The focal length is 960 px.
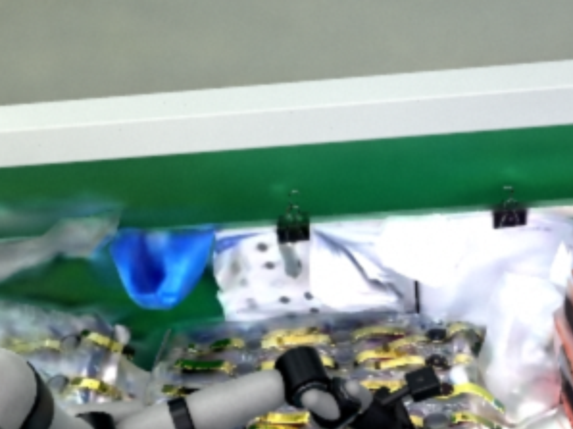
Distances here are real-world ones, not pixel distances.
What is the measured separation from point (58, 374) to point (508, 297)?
76.5 centimetres

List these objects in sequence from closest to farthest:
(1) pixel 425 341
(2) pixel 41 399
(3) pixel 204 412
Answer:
(2) pixel 41 399, (3) pixel 204 412, (1) pixel 425 341

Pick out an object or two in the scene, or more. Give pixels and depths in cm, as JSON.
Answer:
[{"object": "white bag", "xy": [333, 254], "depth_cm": 158.5}]

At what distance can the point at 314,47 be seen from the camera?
1.541m

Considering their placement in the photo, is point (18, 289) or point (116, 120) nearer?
point (116, 120)

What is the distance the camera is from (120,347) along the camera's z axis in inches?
65.93

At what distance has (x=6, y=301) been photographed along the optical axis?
5.805 ft

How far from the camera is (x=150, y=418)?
1191 mm

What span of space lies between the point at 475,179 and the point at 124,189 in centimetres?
61.5

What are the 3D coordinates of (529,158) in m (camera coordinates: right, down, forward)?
(0.412, -0.095, 1.605)

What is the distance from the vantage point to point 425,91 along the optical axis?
895 mm

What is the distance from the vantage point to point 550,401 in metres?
1.511

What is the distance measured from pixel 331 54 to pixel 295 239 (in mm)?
312

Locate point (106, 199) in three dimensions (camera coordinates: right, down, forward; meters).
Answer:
(-0.316, -0.027, 1.723)

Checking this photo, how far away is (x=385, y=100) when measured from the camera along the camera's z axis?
0.891m

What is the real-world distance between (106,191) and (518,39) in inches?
29.57

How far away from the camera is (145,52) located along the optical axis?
1.573 meters

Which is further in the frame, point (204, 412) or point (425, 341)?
point (425, 341)
